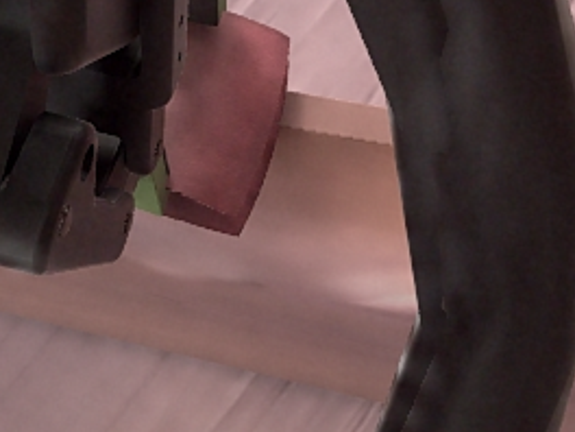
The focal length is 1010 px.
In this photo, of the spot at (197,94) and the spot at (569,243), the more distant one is the spot at (197,94).
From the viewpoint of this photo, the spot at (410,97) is 10.4 centimetres away.
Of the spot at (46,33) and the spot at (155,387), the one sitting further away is the spot at (155,387).
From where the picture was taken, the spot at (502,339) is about 10.0 centimetres away.
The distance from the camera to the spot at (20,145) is 14.5 centimetres.
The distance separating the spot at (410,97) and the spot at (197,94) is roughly 14.6 centimetres.
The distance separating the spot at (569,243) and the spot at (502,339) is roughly 1.2 centimetres.
